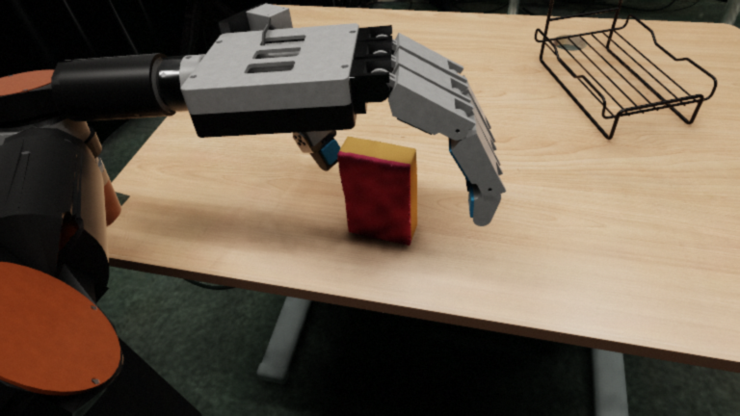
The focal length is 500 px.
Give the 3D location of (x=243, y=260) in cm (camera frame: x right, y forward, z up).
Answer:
(-13.0, 52.0, -5.4)

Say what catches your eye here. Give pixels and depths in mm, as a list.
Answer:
- black wire rack (617,10): 705 mm

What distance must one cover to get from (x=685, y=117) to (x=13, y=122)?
2.336ft

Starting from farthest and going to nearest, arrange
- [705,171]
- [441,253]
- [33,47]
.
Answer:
[33,47] → [705,171] → [441,253]

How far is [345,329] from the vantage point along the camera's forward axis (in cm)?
117.6

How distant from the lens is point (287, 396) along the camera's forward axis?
1.074 meters

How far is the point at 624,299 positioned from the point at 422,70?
0.926 feet

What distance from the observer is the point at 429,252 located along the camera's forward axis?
51.0 cm

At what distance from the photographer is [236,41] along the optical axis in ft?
1.282

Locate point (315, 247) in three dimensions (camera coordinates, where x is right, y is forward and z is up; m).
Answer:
(-0.057, 0.526, -0.041)

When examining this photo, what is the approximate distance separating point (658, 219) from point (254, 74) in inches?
16.88

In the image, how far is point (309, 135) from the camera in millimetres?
481

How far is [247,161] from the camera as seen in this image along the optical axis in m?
0.629

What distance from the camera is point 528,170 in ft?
1.914

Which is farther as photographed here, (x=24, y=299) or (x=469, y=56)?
(x=469, y=56)

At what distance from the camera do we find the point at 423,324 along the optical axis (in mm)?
1175

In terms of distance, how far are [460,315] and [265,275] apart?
19.4cm
